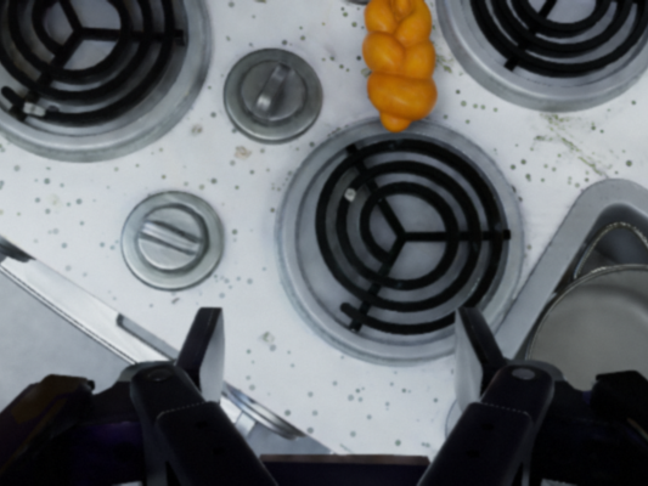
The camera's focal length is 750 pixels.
**Depth check: is point (x=448, y=440) in front of point (x=0, y=160) from the camera's point of view?
(A) Yes
(B) No**
A

**What's the distance to point (x=599, y=63) from the camera position?
(A) 187 millimeters
(B) 896 millimeters
(C) 409 millimeters
(D) 85 millimeters**
C

**Compare the depth of point (x=275, y=299) and point (x=597, y=378); which is closer to the camera?
(A) point (x=275, y=299)
(B) point (x=597, y=378)**
B

**From where this photo was taken, how far away is the hob knob located at (x=266, y=86)?
(A) 1694 millimeters
(B) 392 millimeters
(C) 815 millimeters**
B

**what depth is point (x=174, y=9) at
(A) 975 millimeters
(B) 633 millimeters
(C) 411 millimeters**
C

**Distance from point (x=597, y=378) to point (x=174, y=9)?
(A) 570 millimeters
(B) 980 millimeters
(C) 331 millimeters
(D) 1686 millimeters**
C

**How far into the scene is point (x=428, y=390), counting from the camera?
(A) 216 millimeters
(B) 398 millimeters**
B

